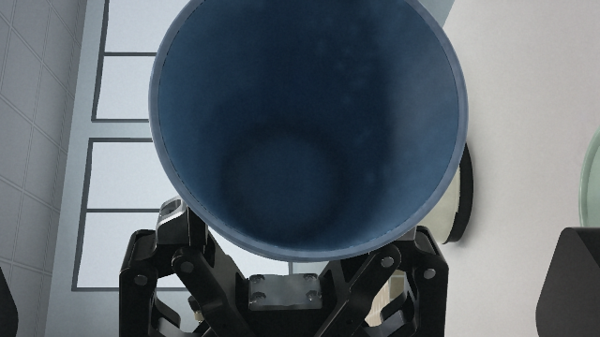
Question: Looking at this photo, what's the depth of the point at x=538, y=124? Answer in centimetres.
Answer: 43.5 cm

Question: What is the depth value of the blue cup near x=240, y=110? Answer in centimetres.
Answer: 21.3 cm

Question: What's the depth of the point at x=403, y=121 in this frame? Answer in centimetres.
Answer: 17.4 cm

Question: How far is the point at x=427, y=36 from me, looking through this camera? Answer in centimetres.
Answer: 14.2 cm

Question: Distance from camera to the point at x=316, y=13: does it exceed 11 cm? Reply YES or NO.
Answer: YES

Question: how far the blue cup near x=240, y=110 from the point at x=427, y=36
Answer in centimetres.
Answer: 9.0 cm

